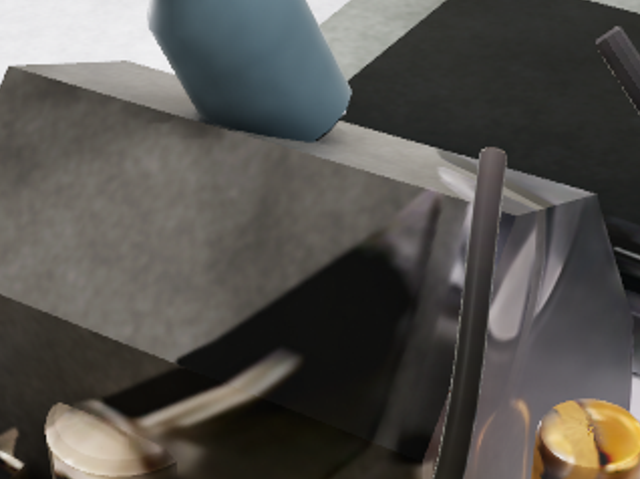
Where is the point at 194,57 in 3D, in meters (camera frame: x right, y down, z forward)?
(-0.021, -0.030, 0.248)

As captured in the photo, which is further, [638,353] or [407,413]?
[638,353]

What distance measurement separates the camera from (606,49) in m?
0.198

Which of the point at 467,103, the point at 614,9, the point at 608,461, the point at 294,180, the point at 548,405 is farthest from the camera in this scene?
the point at 614,9

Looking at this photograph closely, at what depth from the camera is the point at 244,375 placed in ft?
0.789

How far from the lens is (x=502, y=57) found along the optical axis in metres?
0.414

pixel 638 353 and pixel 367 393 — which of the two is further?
pixel 638 353

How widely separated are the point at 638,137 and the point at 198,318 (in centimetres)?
16.9

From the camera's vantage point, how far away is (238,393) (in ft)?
0.790

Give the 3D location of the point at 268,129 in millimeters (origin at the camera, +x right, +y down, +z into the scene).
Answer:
(-9, -19, 255)

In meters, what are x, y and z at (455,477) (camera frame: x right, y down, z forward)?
(0.019, 0.033, 0.204)

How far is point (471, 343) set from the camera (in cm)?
21.2

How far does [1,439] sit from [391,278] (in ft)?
0.314

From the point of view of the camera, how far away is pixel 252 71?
0.815 feet

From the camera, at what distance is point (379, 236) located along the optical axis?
0.238m

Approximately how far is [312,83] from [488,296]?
0.187ft

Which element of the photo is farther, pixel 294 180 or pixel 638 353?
pixel 638 353

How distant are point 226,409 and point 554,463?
5.5cm

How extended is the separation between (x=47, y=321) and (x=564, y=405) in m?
0.091

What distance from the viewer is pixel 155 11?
25.0cm

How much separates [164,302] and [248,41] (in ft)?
0.149

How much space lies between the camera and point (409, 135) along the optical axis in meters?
0.381

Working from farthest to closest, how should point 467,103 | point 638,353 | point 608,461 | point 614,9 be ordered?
point 614,9
point 467,103
point 638,353
point 608,461
